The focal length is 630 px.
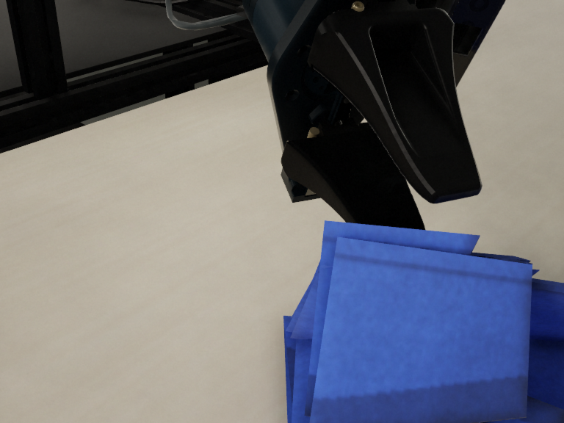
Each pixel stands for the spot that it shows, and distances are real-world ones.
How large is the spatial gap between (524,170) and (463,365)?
28.9cm

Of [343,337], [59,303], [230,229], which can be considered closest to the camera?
[343,337]

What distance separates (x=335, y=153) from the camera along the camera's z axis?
27.5 cm

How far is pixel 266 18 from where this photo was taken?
0.904ft

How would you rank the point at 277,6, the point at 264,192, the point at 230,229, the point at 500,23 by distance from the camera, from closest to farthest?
the point at 277,6, the point at 230,229, the point at 264,192, the point at 500,23

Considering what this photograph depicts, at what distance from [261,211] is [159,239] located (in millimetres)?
69

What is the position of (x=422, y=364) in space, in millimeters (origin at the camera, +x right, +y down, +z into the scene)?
(49, 53, 218)

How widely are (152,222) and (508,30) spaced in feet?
1.846

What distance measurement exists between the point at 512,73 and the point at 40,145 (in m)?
0.458

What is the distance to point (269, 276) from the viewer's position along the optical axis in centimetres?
35.4

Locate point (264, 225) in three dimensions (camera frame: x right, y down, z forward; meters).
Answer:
(-0.011, 0.009, 0.395)

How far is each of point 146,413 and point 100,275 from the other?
0.101 meters

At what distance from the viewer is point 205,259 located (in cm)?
36.4

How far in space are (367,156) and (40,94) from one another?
0.405 meters

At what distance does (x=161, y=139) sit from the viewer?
0.486 metres

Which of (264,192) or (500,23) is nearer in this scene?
(264,192)

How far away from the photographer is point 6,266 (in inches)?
13.77

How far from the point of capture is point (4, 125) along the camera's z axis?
556 millimetres

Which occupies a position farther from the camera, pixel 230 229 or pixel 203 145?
pixel 203 145

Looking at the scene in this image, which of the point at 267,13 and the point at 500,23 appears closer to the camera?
the point at 267,13

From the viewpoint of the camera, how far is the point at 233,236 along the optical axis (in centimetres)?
38.4

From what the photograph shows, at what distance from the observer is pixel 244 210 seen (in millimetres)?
408

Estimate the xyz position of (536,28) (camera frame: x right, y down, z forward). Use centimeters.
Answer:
(31.4, -22.6, 77.9)
